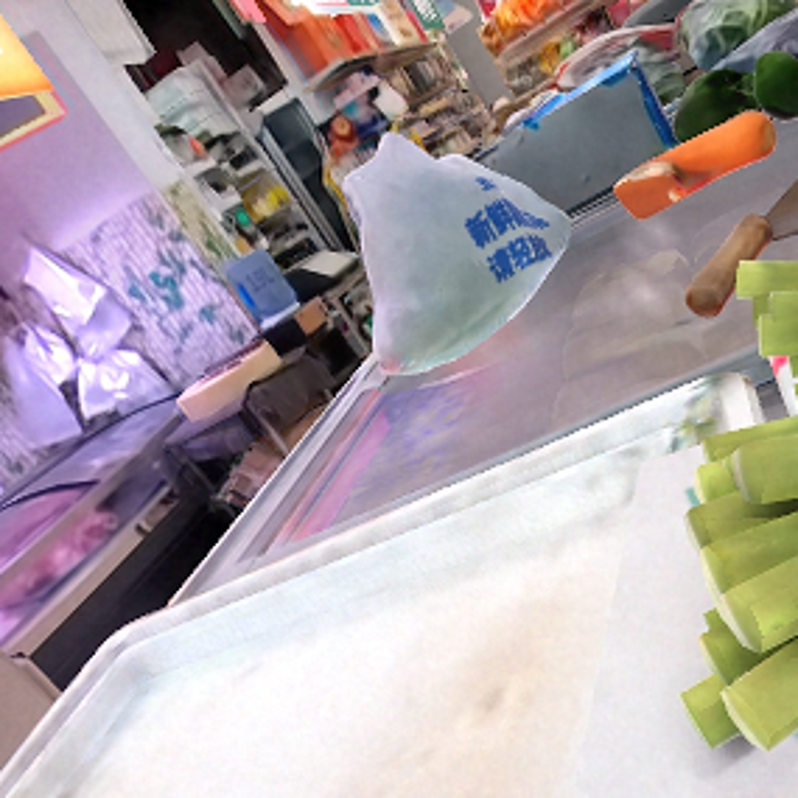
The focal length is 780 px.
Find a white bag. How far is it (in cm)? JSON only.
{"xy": [463, 256], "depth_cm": 79.7}
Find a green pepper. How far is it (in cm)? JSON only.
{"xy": [774, 68], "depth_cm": 89.6}
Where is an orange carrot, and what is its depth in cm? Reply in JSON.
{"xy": [659, 177], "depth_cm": 86.3}
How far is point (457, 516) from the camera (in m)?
0.419
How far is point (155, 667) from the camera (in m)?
0.509
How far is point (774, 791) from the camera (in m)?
0.178
